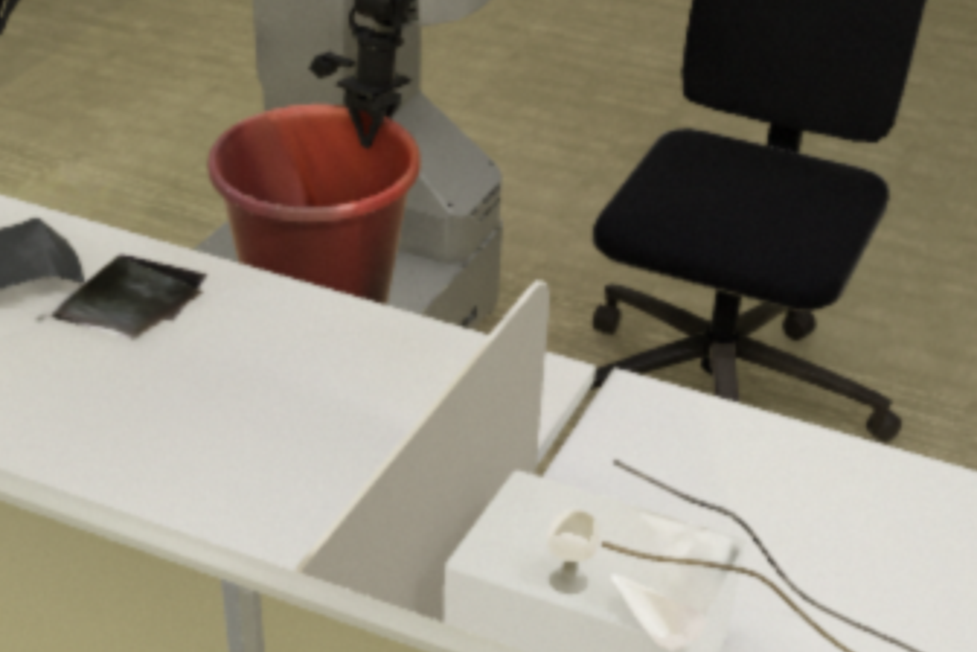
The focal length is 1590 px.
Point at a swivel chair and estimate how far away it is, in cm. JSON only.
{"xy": [676, 225], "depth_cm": 283.3}
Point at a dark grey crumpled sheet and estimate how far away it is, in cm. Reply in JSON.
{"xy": [45, 248], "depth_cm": 213.4}
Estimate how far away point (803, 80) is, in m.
2.915
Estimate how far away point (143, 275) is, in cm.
215.1
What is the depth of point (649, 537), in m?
1.559
